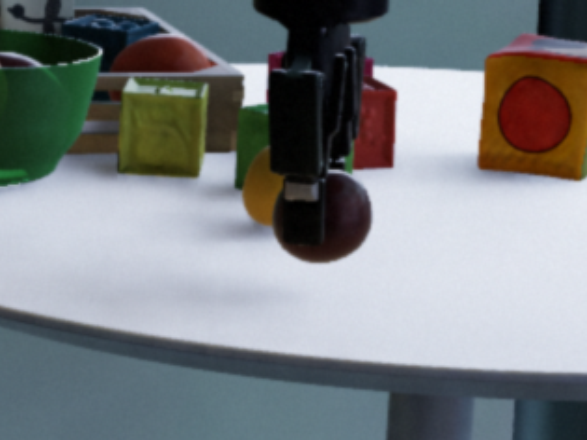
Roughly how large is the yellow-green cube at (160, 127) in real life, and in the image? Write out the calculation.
Real span: about 5.6 cm
Opposite edges: (119, 125), (204, 130)
Span in the image = sqrt((204 - 119)^2 + (130 - 125)^2) = 85 px
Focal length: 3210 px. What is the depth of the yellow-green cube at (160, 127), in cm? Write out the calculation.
Distance from the camera = focal length * real span / span in the image = 3210 * 5.6 / 85 = 211.5 cm
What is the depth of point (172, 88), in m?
2.132
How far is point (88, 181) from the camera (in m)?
2.079
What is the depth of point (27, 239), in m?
1.912
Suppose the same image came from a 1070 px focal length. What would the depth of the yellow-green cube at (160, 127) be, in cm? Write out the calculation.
Distance from the camera = focal length * real span / span in the image = 1070 * 5.6 / 85 = 70.5 cm
